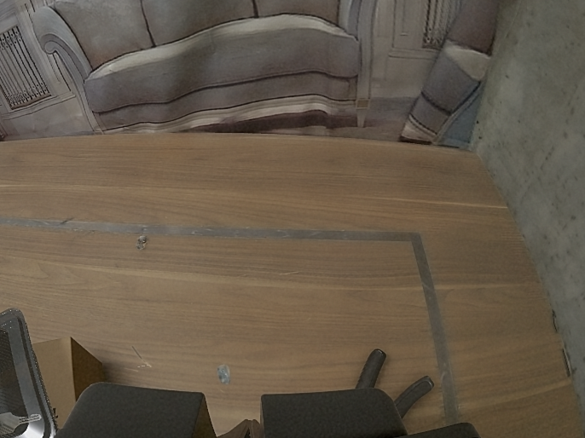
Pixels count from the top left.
Input: Distance from the end of the fingers to the black grip trainer @ 408,395, please.
Output: 258 mm
Input: What's the z-distance of the spot at pixel 376,302 from the camera?
Output: 415 mm
Input: From the fingertips, how far forward (along the gripper axis) is the spot at pixel 210,192?
Output: 443 mm
Input: Q: how far are the fingertips from the spot at pixel 22,308?
Output: 439 mm
Input: I'm aiming for the spot at pixel 210,192: left or right from here?
Output: left
Input: wrist cam: the spot at pixel 210,192 above or below the jaws' center line, how far
Output: 18 mm up
Input: Does the spot at pixel 376,302 appear on the left or right relative to the tool tip?
Output: right
